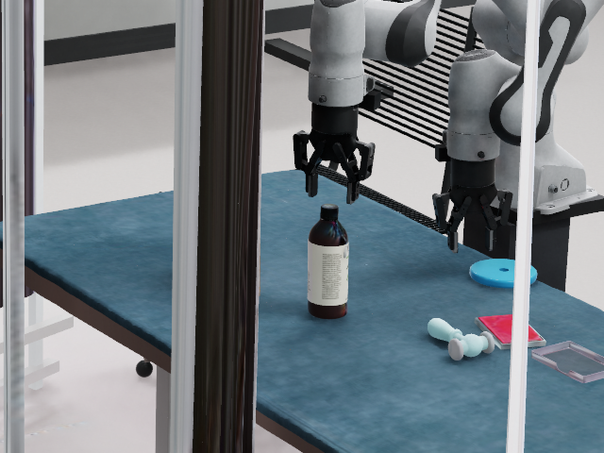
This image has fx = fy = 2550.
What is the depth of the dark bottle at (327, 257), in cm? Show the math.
Real span ≈ 16.9 cm
Edges: (327, 319), (328, 219)
Span in the image = √((328 − 327)² + (319 − 219)²) = 100 px
Distance from the camera = focal length × real span ÷ span in the image = 2550 × 16.9 ÷ 100 = 430.9 cm
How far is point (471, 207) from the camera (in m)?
4.33
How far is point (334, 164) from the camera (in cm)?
579.6
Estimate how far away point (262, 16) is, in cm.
363.8
